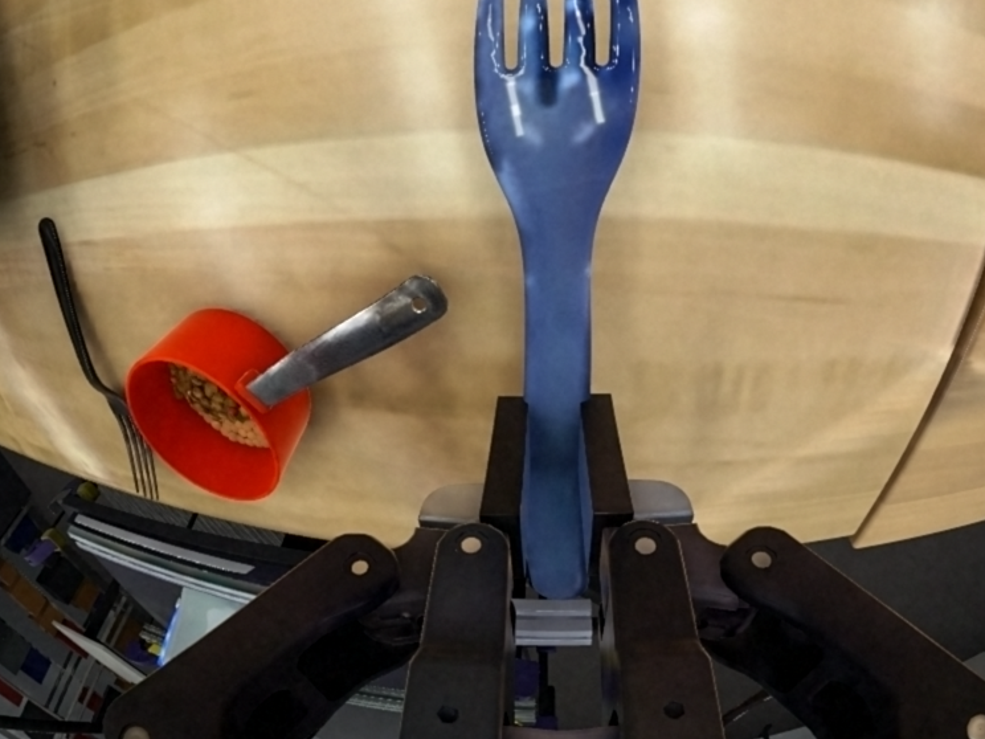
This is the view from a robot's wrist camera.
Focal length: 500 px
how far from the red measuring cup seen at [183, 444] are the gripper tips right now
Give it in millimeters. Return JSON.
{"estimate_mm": 173}
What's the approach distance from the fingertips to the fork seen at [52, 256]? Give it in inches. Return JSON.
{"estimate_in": 2}
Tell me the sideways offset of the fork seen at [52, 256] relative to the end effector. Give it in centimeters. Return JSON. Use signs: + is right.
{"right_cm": -23}
